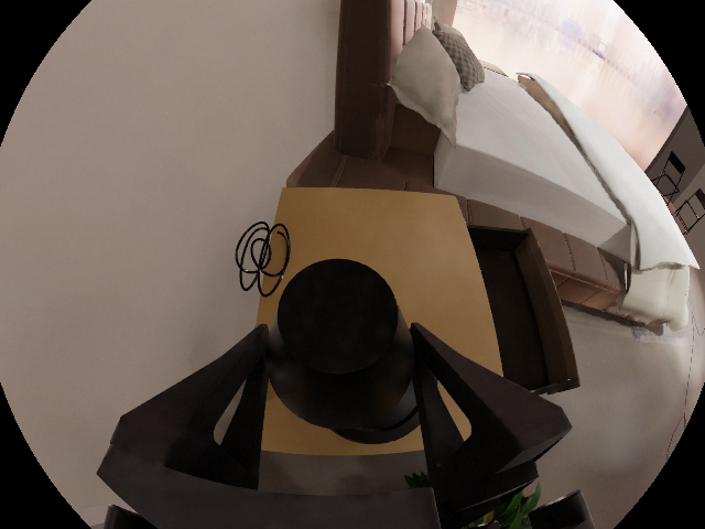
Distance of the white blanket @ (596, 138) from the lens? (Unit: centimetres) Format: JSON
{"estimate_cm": 84.2}

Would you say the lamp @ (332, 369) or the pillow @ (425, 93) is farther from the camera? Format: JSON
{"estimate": "pillow"}

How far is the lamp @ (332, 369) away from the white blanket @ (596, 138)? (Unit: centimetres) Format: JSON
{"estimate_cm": 175.4}

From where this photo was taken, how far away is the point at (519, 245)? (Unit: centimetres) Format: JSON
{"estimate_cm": 64.3}

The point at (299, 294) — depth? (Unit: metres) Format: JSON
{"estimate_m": 0.051}

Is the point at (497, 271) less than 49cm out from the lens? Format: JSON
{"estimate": false}

